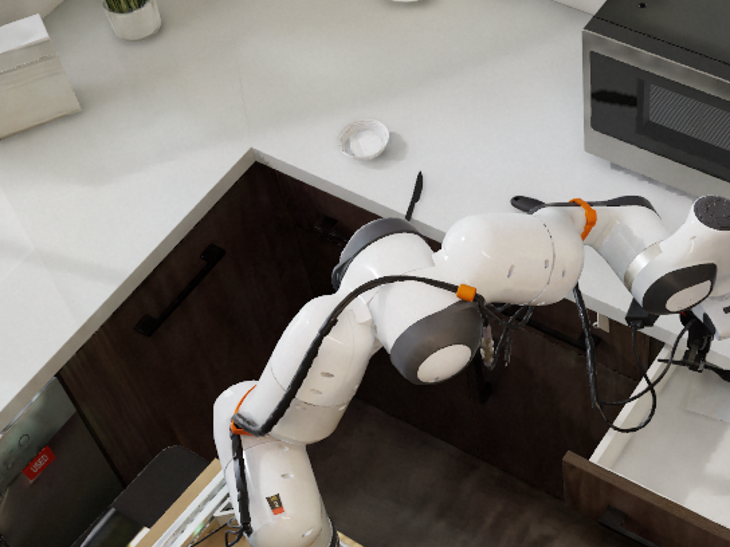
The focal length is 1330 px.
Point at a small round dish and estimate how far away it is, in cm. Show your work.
Pixel: (367, 134)
Endpoints: (337, 140), (387, 140)
Size in pixels = 387 − 337 = 50 px
Physical size ≈ 9.1 cm
Depth = focal length × physical size ÷ size in pixels = 1330 × 9.1 ÷ 50 = 242.1 cm
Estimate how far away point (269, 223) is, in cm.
257.6
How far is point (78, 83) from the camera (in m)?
2.529
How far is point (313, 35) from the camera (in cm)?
257.0
